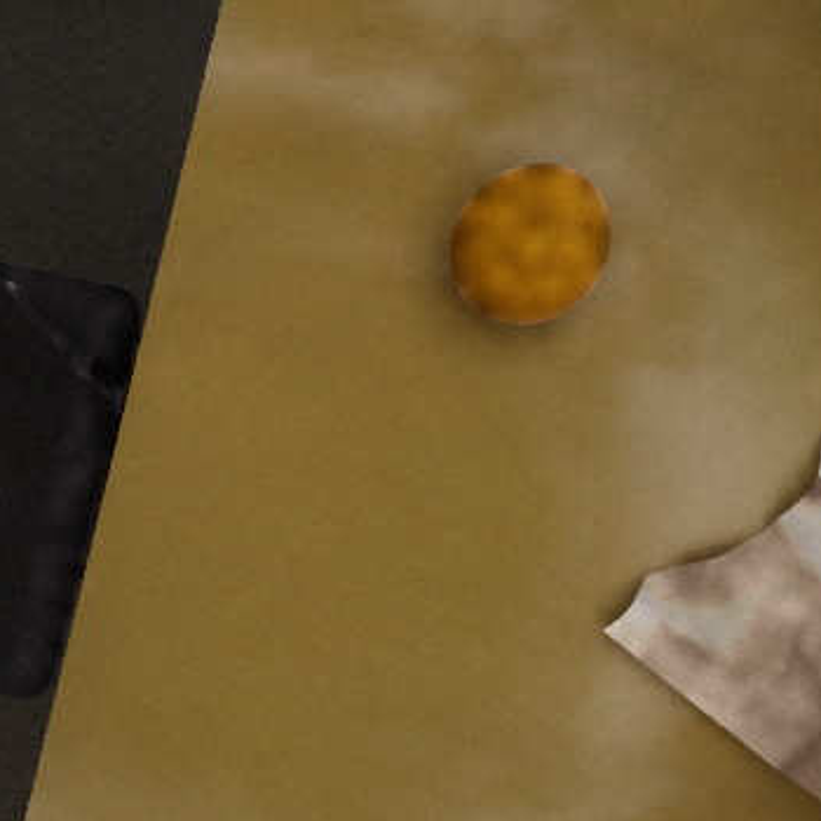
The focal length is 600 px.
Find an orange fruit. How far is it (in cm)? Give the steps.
Location: (512, 224)
Edges: (450, 243), (609, 243)
Size in the image = 609 - 450 = 159 px
Actual size ≈ 6.9 cm
Depth = focal length * actual size / size in the image = 600 * 6.9 / 159 = 26.0 cm
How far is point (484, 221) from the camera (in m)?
0.265
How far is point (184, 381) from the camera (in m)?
0.329
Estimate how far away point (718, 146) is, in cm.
31.1
